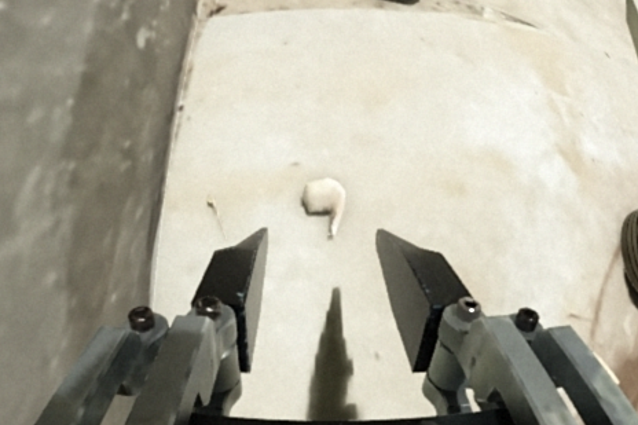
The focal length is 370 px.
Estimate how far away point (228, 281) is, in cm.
8.5
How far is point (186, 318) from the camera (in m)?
0.06
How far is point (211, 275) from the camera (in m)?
0.09
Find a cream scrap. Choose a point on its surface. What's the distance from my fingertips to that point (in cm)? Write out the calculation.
Where the fingertips would meet: pixel (322, 235), depth ≈ 13.3 cm
Cream scrap: pixel (315, 195), depth ≈ 17.8 cm
Forward = object depth - fingertip depth = 17.8 - 13.3 = 4.5 cm
Right of the fingertips ≈ 0.3 cm
Down from the fingertips ≈ -2.1 cm
Straight-line distance = √(forward² + right² + down²) = √(4.5² + 0.3² + (-2.1)²) = 5.0 cm
